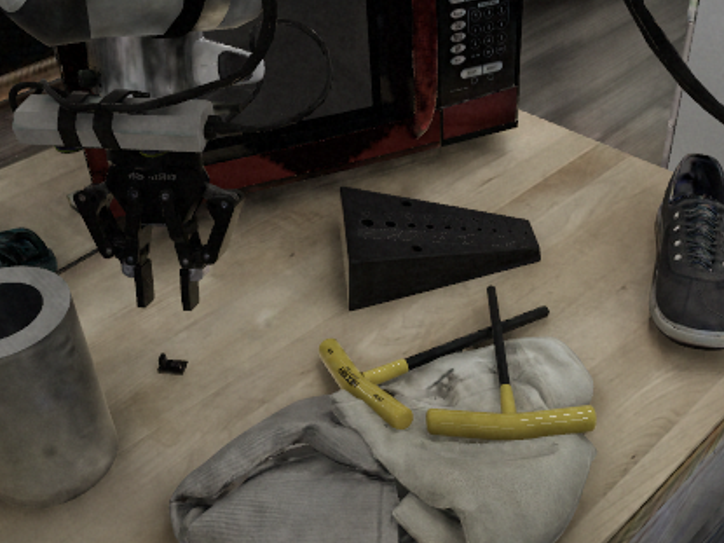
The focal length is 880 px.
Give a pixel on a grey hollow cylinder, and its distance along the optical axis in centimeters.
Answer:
(7, 322), 65.7 centimeters

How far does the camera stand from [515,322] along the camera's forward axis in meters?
0.786

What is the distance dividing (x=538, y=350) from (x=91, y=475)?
1.211 ft

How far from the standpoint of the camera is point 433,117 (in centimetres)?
97.5

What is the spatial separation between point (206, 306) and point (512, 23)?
0.446 metres

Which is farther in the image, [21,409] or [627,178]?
[627,178]

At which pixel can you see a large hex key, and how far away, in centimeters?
(463, 426), 66.8 centimeters

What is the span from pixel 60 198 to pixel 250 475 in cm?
50.2

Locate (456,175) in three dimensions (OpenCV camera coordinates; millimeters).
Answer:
(107, -109, 1003)

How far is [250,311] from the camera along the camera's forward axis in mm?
834

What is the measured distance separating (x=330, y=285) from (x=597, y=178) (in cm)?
34.0

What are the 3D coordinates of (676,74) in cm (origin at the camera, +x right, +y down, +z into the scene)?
(11.9, -7.5, 33.2)

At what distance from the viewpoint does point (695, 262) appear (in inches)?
30.45

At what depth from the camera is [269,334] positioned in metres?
0.808

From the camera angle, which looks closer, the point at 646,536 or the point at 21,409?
the point at 21,409

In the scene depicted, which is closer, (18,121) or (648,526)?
(18,121)

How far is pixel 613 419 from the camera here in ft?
2.323

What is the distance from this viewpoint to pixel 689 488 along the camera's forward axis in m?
0.741

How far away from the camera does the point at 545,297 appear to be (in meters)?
0.830

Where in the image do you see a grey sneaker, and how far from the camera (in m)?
(693, 259), 0.777 m

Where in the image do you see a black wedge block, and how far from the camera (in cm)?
[374, 240], 83.9 cm
